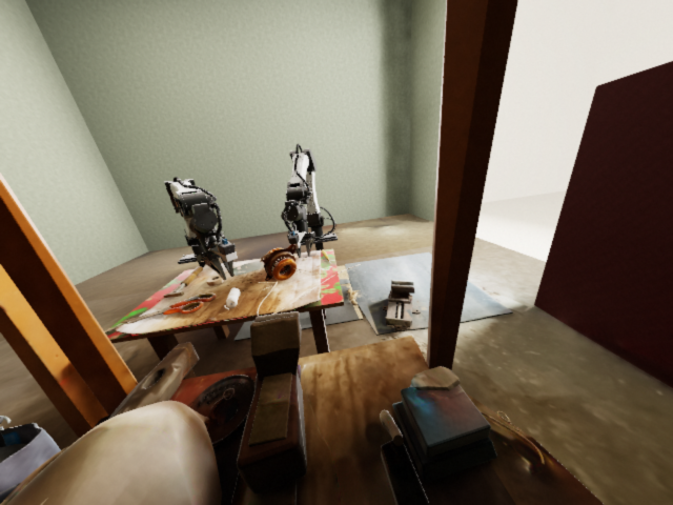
Question: depth check: the blue box @ x=465, y=461 beyond the brown motor stator @ x=278, y=263?
Answer: No

Question: What's the as-the-crow-flies distance from the spot at x=620, y=431 to the blue box @ x=465, y=461? In centimeters, please. Reply in plain English.
Answer: As the crow flies, the spot at x=620, y=431 to the blue box @ x=465, y=461 is 54.5 centimetres.

Question: the depth at the spot at x=320, y=227? In centimeters, please. Reply in plain English.
Answer: Seen from the camera, the spot at x=320, y=227 lies at a depth of 106.4 centimetres.

